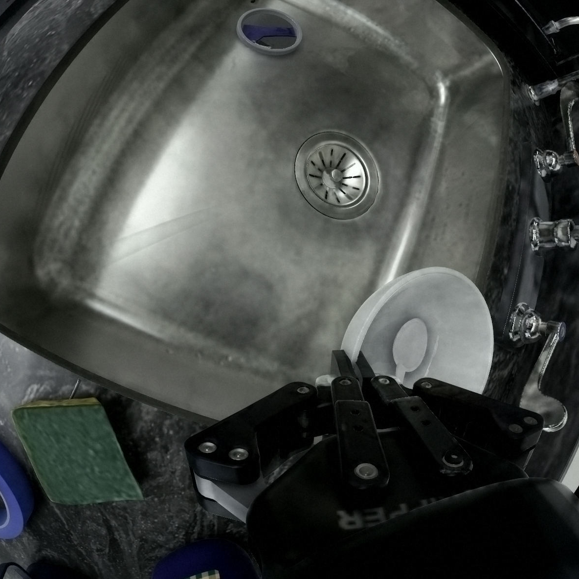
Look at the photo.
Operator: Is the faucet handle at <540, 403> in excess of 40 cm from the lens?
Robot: no
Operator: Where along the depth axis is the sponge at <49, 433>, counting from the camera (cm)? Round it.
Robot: 13
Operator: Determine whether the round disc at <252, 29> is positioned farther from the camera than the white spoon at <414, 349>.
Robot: yes
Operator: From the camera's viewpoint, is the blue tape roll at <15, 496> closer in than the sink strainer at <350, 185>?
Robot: yes
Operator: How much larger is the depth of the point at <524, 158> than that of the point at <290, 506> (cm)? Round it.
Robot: 20
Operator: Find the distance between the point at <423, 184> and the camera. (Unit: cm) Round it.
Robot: 38
